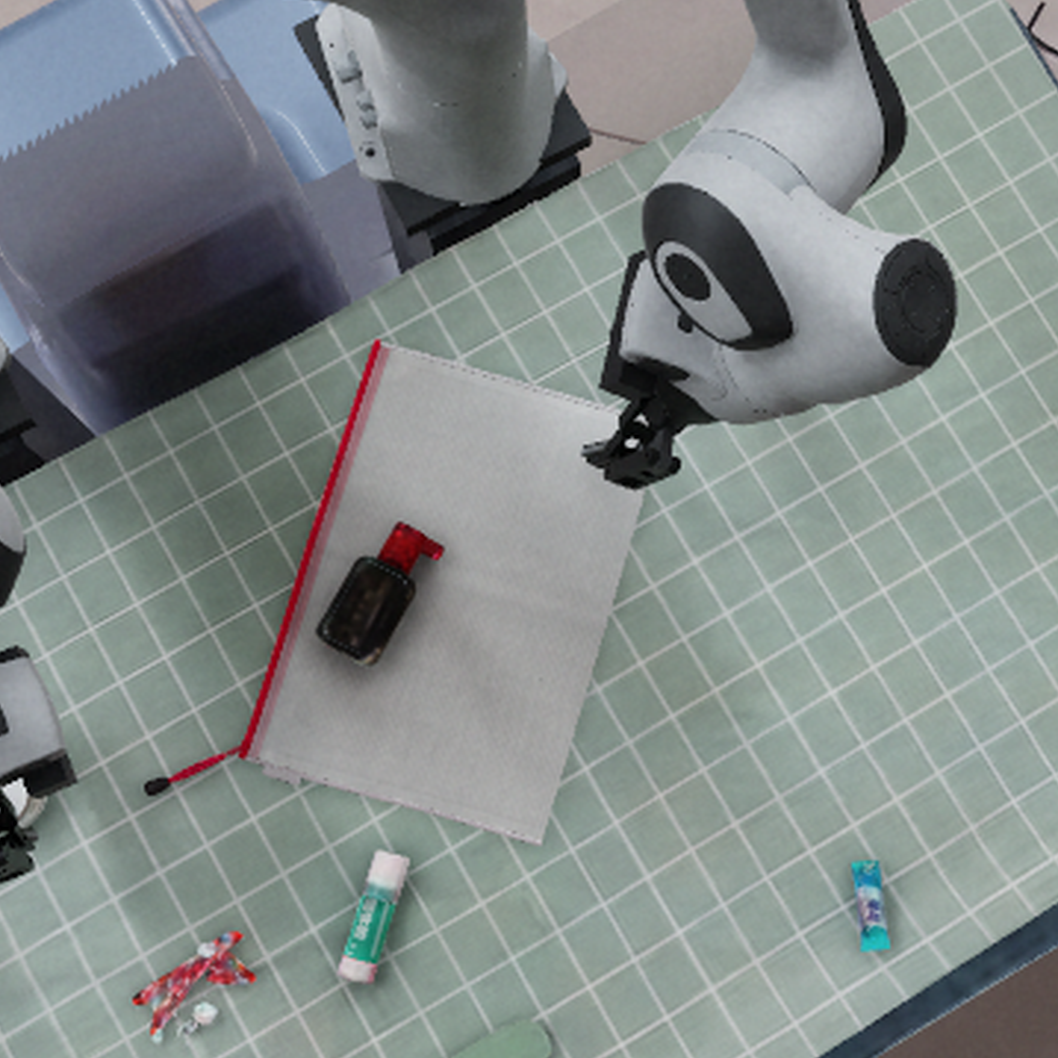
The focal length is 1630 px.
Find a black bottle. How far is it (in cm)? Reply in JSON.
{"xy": [390, 596], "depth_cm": 123.0}
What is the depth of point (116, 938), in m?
1.206
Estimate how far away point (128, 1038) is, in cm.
119.1
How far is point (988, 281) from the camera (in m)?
1.322
